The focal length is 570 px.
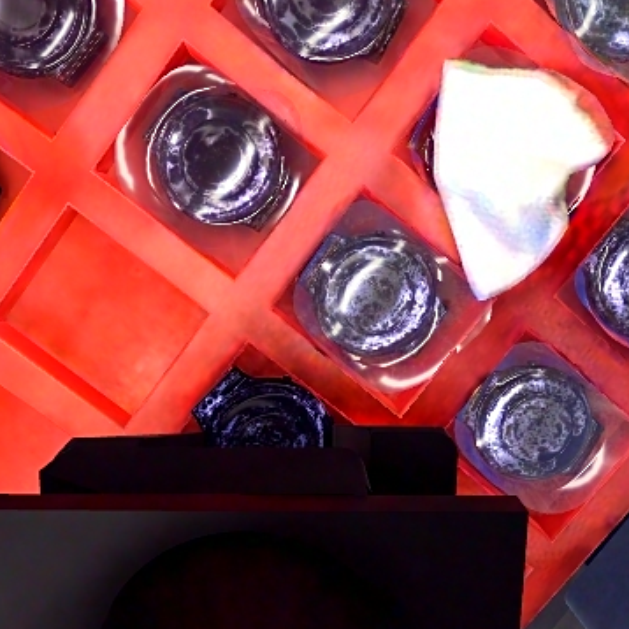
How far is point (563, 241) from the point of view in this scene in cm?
21.4

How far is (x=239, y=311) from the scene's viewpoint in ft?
0.698

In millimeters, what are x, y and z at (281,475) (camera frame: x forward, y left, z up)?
(121, 7, -33)

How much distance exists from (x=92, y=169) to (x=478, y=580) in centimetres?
17.6

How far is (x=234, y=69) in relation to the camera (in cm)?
19.9

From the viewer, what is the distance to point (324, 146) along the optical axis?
20.4 cm

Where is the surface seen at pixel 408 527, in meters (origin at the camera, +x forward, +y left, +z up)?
(0.106, -0.017, -0.038)

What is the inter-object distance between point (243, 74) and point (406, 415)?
0.139 meters

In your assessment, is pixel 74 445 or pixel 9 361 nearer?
pixel 74 445

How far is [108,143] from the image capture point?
0.659 ft

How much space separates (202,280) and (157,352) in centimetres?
4.0

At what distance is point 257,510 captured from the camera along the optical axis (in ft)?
0.342

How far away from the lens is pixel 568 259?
215 mm

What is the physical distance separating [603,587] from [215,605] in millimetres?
456

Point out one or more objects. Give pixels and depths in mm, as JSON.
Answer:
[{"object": "white cloth", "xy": [515, 225], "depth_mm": 201}]

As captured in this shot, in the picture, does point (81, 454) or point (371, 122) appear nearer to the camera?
point (81, 454)

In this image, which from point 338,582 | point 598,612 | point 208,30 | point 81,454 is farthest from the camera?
point 598,612

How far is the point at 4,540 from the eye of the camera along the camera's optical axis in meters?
0.104
